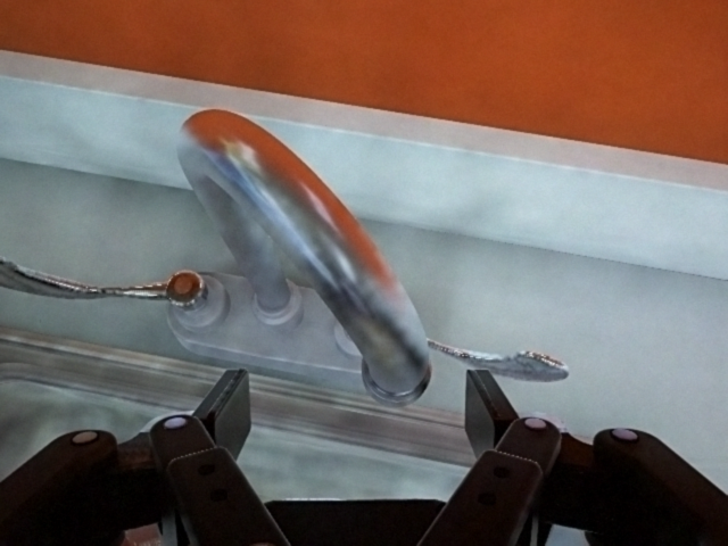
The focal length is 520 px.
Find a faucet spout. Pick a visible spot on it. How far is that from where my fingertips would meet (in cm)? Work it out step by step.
Where the fingertips would meet: at (357, 388), depth ≈ 17.6 cm
Faucet spout: at (240, 200), depth ≈ 11.9 cm
Ahead = object depth - fingertip depth = 11.9 - 17.6 = -5.7 cm
Right of the fingertips ≈ -2.6 cm
Down from the fingertips ≈ -5.5 cm
Straight-line distance = sqrt(ahead^2 + right^2 + down^2) = sqrt((-5.7)^2 + (-2.6)^2 + (-5.5)^2) = 8.3 cm
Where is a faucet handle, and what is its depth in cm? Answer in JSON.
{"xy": [187, 299], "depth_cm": 29.0}
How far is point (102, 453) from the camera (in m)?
0.112
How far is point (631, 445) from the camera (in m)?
0.112
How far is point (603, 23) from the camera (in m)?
0.213
